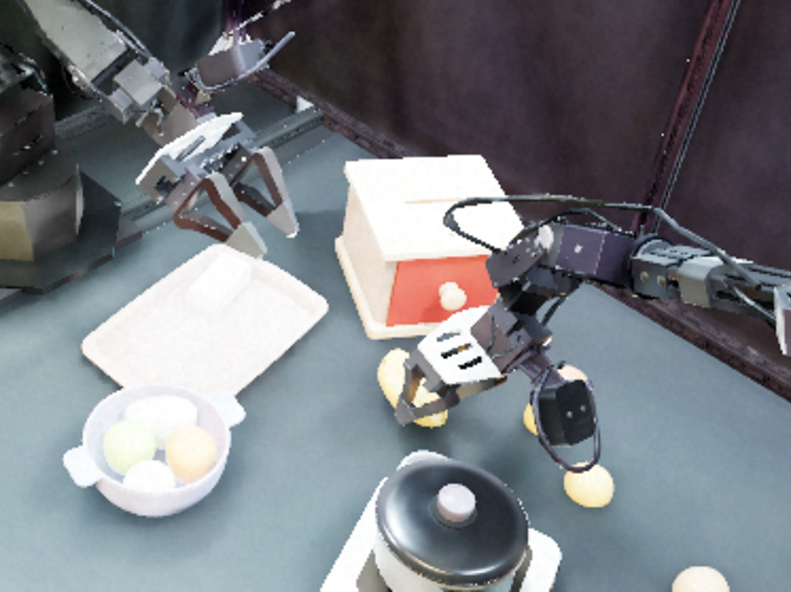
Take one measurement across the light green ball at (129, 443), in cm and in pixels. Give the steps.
Real span ≈ 4.3 cm
Edges: (106, 456), (152, 431)
Apparent span = √((152 − 106)² + (456 − 431)²) = 52 px
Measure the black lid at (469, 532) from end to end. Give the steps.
Real span ≈ 11.1 cm
Edges: (381, 488), (521, 558)
Apparent span = √((521 − 381)² + (558 − 488)²) = 157 px
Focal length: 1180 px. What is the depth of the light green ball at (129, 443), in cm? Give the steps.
Distance from the camera = focal length × real span / apparent span = 1180 × 4.3 / 52 = 97.6 cm
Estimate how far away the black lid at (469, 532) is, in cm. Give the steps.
Distance from the camera = focal length × real span / apparent span = 1180 × 11.1 / 157 = 83.4 cm
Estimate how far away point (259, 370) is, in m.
1.091
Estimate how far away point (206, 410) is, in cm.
100.5
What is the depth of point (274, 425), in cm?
105.6
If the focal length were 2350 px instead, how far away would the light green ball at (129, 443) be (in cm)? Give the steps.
Distance from the camera = focal length × real span / apparent span = 2350 × 4.3 / 52 = 194.3 cm
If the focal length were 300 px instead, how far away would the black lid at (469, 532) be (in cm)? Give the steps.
Distance from the camera = focal length × real span / apparent span = 300 × 11.1 / 157 = 21.2 cm
